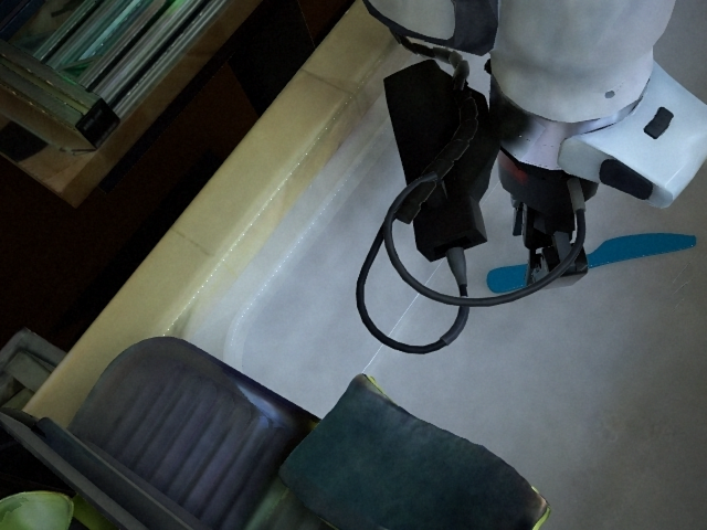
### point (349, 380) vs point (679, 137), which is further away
point (349, 380)

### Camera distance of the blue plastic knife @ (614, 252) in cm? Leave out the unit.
66.8

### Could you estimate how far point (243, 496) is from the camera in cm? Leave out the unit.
42.4

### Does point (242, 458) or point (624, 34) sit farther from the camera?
point (242, 458)

